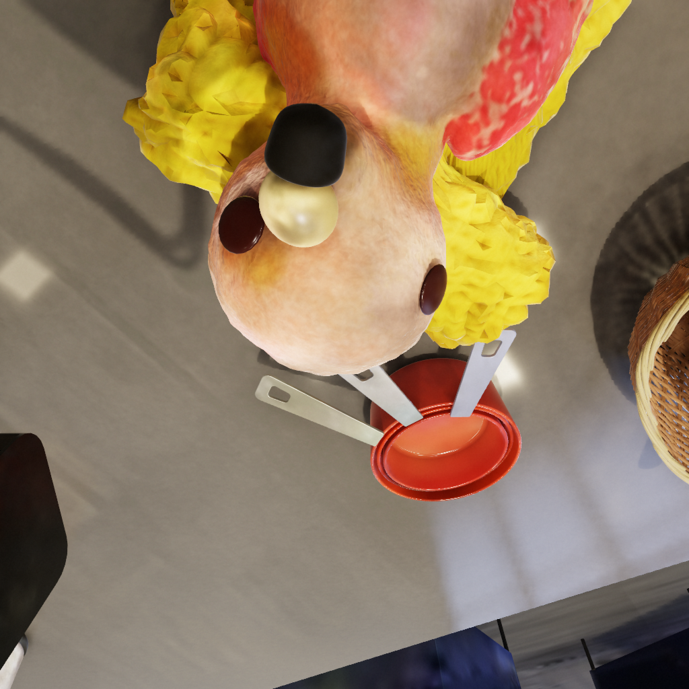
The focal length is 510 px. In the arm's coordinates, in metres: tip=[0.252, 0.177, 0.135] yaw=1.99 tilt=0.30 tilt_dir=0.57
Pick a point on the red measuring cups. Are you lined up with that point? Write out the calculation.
Red measuring cups: at (314, 410)
Spot straight below the gripper: (354, 254)
Gap right in the image: about -0.016 m
Gap up in the image: about -0.153 m
Image right, in the arm's axes = (cos(yaw), sin(yaw)) = (cos(1.99), sin(1.99)) = (-0.407, 0.913)
Image up, in the arm's axes = (-sin(yaw), cos(yaw)) = (-0.913, -0.407)
Move = gap right * image right + gap up * image up = -0.016 * (-0.407, 0.913) + (-0.153) * (-0.913, -0.407) = (0.146, 0.048) m
Target = tip + move = (0.252, 0.177) + (0.146, 0.048) = (0.398, 0.225) m
Distance to move = sqrt(0.146^2 + 0.048^2) = 0.154 m
Lined up (within 0.02 m)? 0.154 >= 0.02, so no
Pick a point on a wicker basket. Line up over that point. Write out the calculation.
Wicker basket: at (669, 288)
Spot straight below the gripper: (354, 254)
Gap right in the image: about 0.162 m
Gap up in the image: about -0.072 m
Image right, in the arm's axes = (cos(yaw), sin(yaw)) = (cos(1.99), sin(1.99)) = (-0.407, 0.913)
Image up, in the arm's axes = (-sin(yaw), cos(yaw)) = (-0.913, -0.407)
Move = gap right * image right + gap up * image up = 0.162 * (-0.407, 0.913) + (-0.072) * (-0.913, -0.407) = (0.000, 0.177) m
Target = tip + move = (0.252, 0.177) + (0.000, 0.177) = (0.252, 0.354) m
Distance to move = sqrt(0.000^2 + 0.177^2) = 0.177 m
Lined up already (within 0.02 m)? 0.177 >= 0.02, so no
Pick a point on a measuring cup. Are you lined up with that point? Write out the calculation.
Measuring cup: at (469, 437)
Spot straight below the gripper: (354, 254)
Gap right in the image: about 0.089 m
Gap up in the image: about -0.204 m
Image right, in the arm's axes = (cos(yaw), sin(yaw)) = (cos(1.99), sin(1.99)) = (-0.407, 0.913)
Image up, in the arm's axes = (-sin(yaw), cos(yaw)) = (-0.913, -0.407)
Move = gap right * image right + gap up * image up = 0.089 * (-0.407, 0.913) + (-0.204) * (-0.913, -0.407) = (0.150, 0.164) m
Target = tip + move = (0.252, 0.177) + (0.150, 0.164) = (0.402, 0.341) m
Distance to move = sqrt(0.150^2 + 0.164^2) = 0.222 m
Lined up (within 0.02 m)? 0.222 >= 0.02, so no
